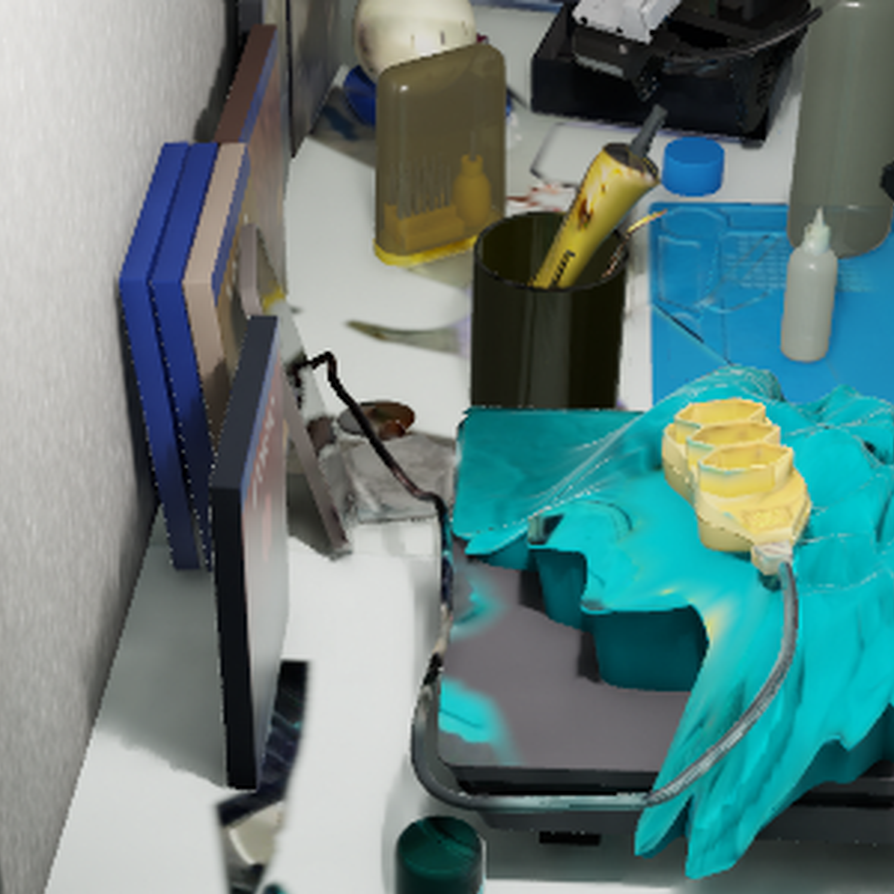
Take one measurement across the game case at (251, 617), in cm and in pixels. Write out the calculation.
Physical size ≈ 20.0 cm
Edges: (241, 342), (258, 786)
Size in the image = sqrt((258 - 241)^2 + (786 - 342)^2) = 444 px
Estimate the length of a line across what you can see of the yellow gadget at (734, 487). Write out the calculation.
Physical size ≈ 4.7 cm
Edges: (694, 511), (792, 455)
Size in the image = sqrt((792 - 694)^2 + (511 - 455)^2) = 113 px
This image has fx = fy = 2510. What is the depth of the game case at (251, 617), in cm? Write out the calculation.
Distance = focal length * physical size / size in the image = 2510 * 20.0 / 444 = 113.1 cm
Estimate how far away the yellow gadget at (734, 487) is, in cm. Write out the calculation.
Distance = focal length * physical size / size in the image = 2510 * 4.7 / 113 = 104.4 cm
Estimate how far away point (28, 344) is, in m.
1.013
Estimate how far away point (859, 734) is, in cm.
101.3
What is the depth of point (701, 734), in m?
1.016
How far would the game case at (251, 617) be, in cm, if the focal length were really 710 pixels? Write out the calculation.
Distance = focal length * physical size / size in the image = 710 * 20.0 / 444 = 32.0 cm
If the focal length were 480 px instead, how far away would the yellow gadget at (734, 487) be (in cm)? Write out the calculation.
Distance = focal length * physical size / size in the image = 480 * 4.7 / 113 = 20.0 cm
